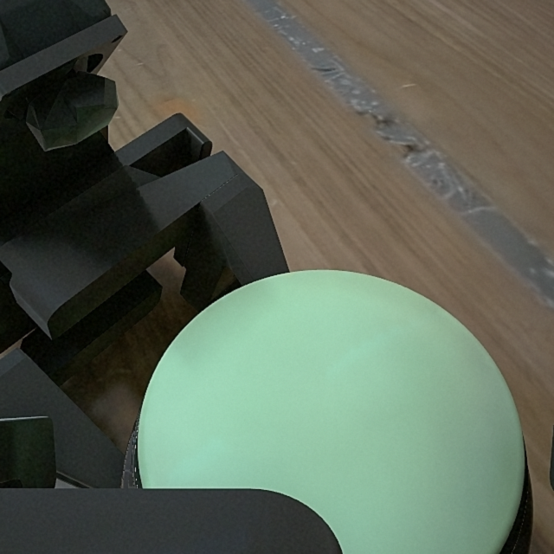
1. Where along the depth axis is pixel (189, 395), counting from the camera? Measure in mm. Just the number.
110
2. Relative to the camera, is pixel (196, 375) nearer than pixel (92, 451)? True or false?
true
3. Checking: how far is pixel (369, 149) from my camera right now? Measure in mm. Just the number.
288
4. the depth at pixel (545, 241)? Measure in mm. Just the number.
246
